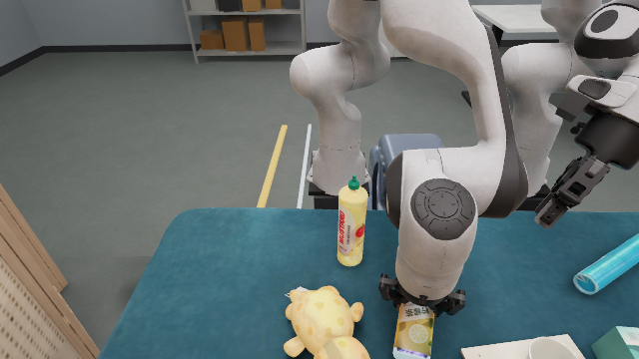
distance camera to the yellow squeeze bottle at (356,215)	71.9 cm
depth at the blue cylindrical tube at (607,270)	74.1 cm
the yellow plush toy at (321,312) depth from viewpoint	61.6 cm
